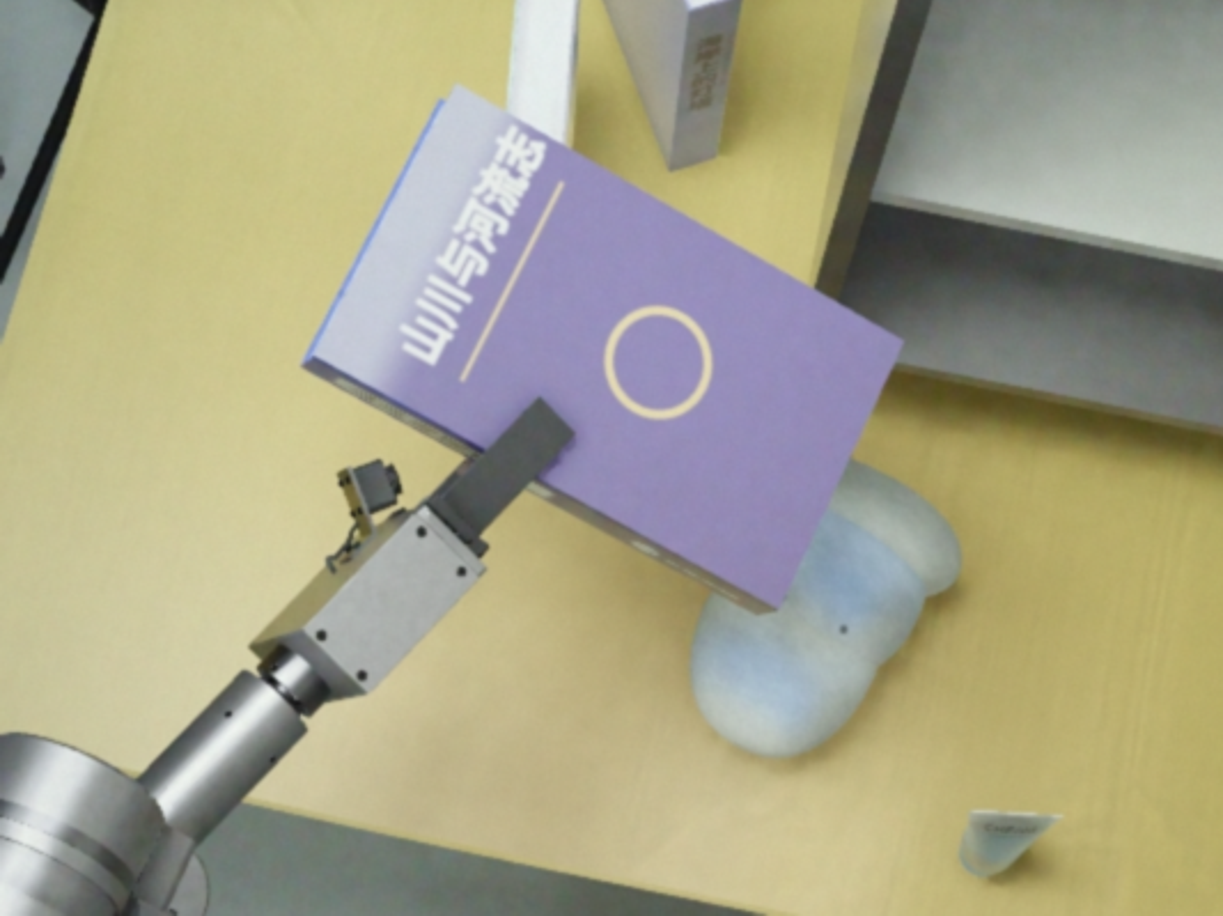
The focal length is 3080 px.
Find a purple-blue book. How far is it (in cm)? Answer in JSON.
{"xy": [448, 281], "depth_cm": 152.1}
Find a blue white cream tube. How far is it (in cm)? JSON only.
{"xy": [999, 850], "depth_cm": 181.4}
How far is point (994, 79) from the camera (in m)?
1.673
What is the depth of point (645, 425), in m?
1.546
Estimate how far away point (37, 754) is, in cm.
115.0
